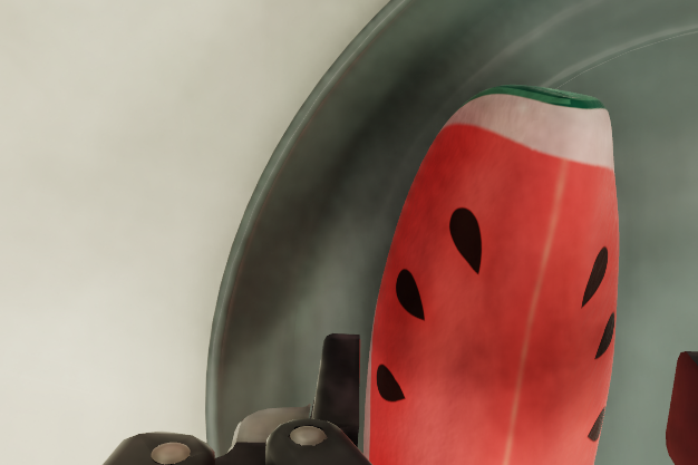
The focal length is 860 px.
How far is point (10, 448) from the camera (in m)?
0.234
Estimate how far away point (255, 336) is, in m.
0.196
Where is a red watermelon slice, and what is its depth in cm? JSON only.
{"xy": [482, 234], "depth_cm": 15.4}
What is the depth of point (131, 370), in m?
0.226
